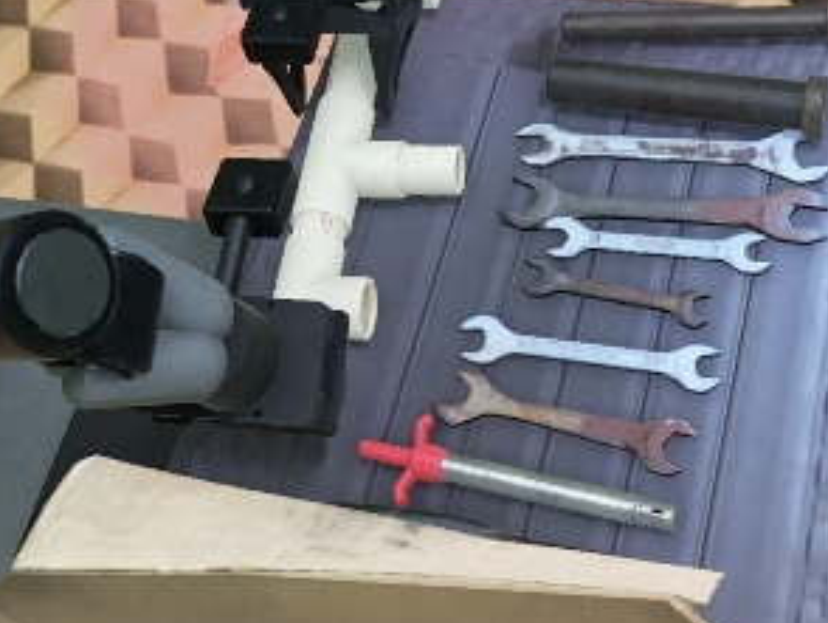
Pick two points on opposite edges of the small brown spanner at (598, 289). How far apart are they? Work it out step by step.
Actual size ≈ 9.0 cm
Edge pixels: (542, 279), (692, 308)
Size in the image = √((692 - 542)² + (308 - 279)²) = 153 px
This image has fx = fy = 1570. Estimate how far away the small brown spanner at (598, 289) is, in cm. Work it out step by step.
Distance from the camera = focal length × actual size / size in the image = 1570 × 9.0 / 153 = 92.4 cm
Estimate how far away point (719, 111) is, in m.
0.96
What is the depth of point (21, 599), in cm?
69.2
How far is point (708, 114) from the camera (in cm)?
96.7
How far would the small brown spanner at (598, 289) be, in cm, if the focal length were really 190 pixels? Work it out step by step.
Distance from the camera = focal length × actual size / size in the image = 190 × 9.0 / 153 = 11.2 cm
